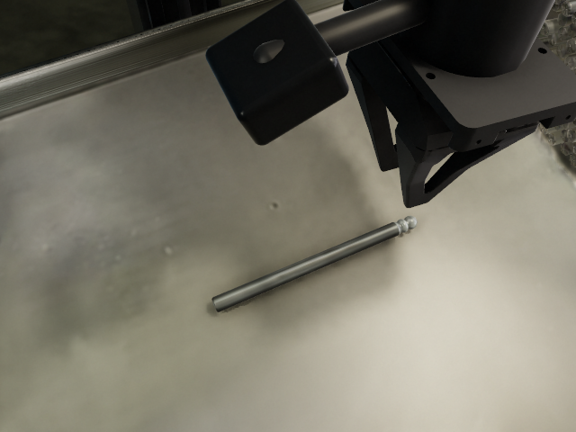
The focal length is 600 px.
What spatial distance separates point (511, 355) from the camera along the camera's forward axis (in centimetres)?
36.1

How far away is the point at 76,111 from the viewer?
16.84 inches

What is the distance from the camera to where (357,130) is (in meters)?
0.434

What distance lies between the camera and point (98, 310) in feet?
1.206

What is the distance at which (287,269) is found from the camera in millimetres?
373

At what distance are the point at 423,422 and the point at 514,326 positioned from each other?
8.5cm

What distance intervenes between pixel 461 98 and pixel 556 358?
20.5 centimetres

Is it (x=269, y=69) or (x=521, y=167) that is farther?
(x=521, y=167)

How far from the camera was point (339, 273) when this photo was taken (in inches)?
15.13

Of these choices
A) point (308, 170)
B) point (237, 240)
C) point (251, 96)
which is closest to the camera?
point (251, 96)

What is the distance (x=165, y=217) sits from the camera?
0.397 metres

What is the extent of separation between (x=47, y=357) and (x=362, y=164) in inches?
9.35

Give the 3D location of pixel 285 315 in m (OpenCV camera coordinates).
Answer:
(-0.001, 0.061, 0.370)

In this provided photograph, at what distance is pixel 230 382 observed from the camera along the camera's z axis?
0.350 meters

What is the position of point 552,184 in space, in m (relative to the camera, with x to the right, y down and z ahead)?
(0.185, -0.022, 0.420)

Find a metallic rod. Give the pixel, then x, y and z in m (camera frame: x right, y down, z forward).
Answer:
(229, 301), at (-0.036, 0.051, 0.363)

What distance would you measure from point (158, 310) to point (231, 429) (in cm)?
8.5

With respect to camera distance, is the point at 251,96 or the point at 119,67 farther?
the point at 119,67
